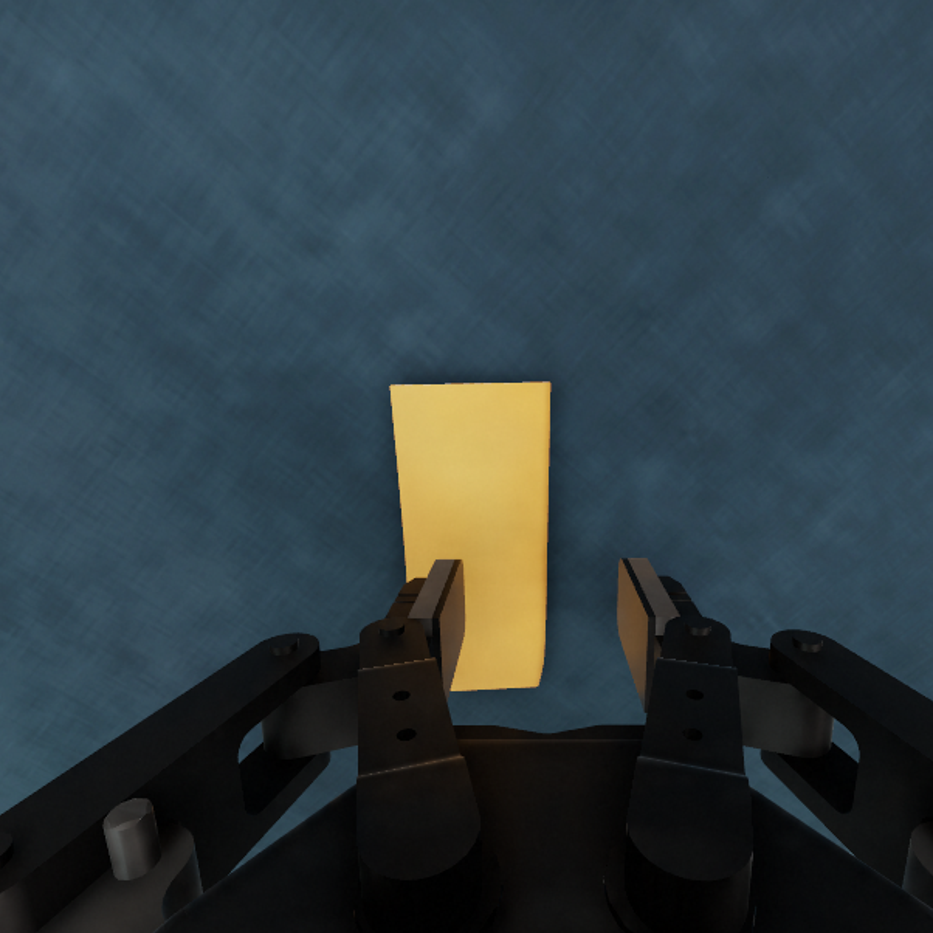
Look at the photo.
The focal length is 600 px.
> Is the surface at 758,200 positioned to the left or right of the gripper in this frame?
right
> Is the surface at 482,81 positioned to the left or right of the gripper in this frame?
left
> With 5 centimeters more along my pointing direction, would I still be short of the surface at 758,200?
No
